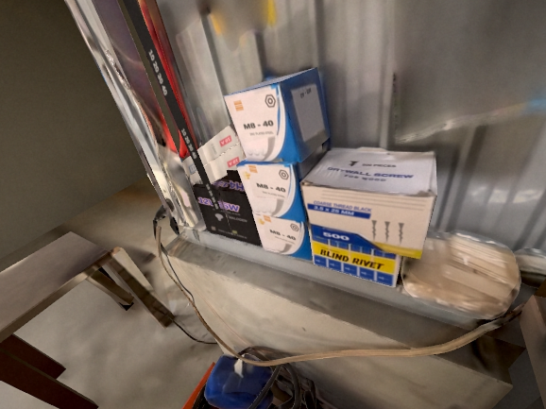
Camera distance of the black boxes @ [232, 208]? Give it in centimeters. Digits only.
35.5
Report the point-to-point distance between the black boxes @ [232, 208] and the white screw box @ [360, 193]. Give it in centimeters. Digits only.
20.4
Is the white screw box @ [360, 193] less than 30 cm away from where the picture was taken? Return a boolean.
True
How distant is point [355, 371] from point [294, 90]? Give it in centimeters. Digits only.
41.9
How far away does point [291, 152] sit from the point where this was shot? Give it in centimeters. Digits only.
24.6
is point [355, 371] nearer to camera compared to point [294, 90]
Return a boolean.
False
